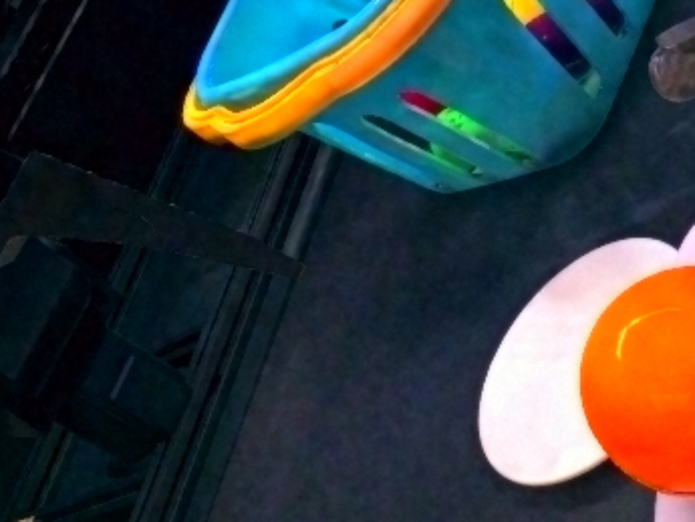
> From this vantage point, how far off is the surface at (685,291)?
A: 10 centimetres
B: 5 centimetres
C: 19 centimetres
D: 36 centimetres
D
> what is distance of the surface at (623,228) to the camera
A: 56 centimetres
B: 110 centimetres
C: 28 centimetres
A
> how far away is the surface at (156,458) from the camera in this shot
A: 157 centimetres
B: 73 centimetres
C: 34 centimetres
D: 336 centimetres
B
